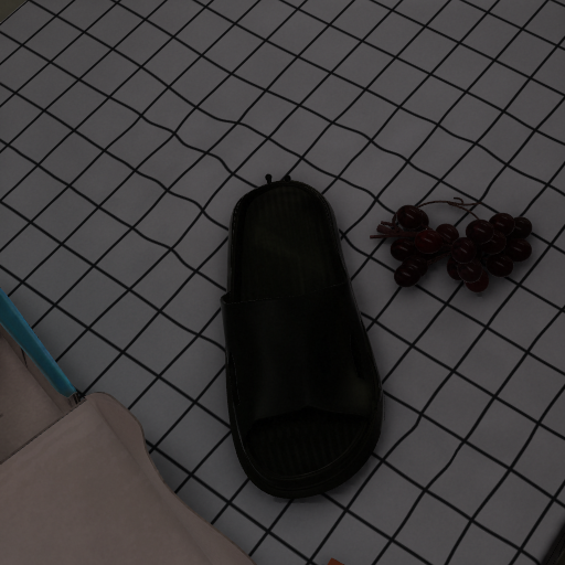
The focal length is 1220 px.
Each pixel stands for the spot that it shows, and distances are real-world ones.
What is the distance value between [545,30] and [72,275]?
1.612 ft

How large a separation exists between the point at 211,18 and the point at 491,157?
0.310 m

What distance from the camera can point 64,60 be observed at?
1.149 metres

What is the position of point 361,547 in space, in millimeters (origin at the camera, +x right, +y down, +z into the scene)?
(56, 190, 870)

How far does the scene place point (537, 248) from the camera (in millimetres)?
999

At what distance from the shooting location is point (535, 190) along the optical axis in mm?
1029

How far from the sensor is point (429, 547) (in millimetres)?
866

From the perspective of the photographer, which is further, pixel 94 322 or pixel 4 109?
pixel 4 109

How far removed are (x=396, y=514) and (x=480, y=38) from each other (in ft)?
1.567

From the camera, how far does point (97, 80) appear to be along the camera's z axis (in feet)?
3.715

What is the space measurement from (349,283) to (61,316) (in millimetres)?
239

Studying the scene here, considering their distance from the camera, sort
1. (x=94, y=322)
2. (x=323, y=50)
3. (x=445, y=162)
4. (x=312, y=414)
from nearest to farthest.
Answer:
(x=312, y=414) < (x=94, y=322) < (x=445, y=162) < (x=323, y=50)

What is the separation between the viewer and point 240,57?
3.726 feet

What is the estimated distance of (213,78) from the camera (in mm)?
1124

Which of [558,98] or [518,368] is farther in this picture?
[558,98]

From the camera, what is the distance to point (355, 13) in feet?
3.797

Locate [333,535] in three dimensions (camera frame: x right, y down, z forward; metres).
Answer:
(0.037, 0.182, 0.876)
